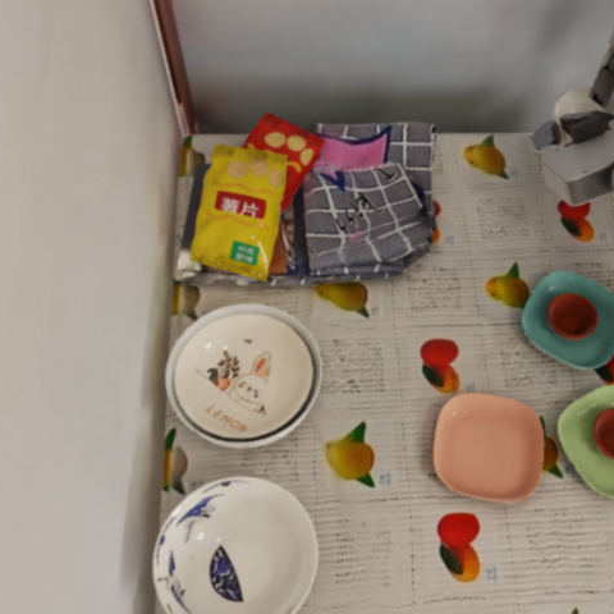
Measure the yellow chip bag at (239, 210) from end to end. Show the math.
True span ≈ 18.1 cm
Edge pixels: (228, 271), (251, 149)
Span in pixels = √((251 − 228)² + (271 − 149)²) = 124 px
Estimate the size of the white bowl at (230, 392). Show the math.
True span ≈ 18.0 cm
Edge pixels: (173, 376), (311, 376)
Span in pixels = 311 − 173 = 138 px
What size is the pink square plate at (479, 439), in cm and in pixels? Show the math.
True span ≈ 14.6 cm
Edge pixels: (433, 439), (543, 455)
Span in pixels = √((543 − 433)² + (455 − 439)²) = 111 px
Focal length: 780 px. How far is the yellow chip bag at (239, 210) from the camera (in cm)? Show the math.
Depth = focal length × true span / span in pixels = 780 × 18.1 / 124 = 113.9 cm
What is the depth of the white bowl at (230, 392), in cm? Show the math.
Depth = focal length × true span / span in pixels = 780 × 18.0 / 138 = 101.7 cm
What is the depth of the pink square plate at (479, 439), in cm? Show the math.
Depth = focal length × true span / span in pixels = 780 × 14.6 / 111 = 102.6 cm
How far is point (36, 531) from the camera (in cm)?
63.1
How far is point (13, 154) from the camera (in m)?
0.601
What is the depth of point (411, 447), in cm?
105.6
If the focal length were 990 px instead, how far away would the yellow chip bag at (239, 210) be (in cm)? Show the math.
Depth = focal length × true span / span in pixels = 990 × 18.1 / 124 = 144.5 cm
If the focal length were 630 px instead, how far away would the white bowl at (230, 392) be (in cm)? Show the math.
Depth = focal length × true span / span in pixels = 630 × 18.0 / 138 = 82.2 cm
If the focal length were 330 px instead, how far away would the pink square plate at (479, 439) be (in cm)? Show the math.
Depth = focal length × true span / span in pixels = 330 × 14.6 / 111 = 43.4 cm
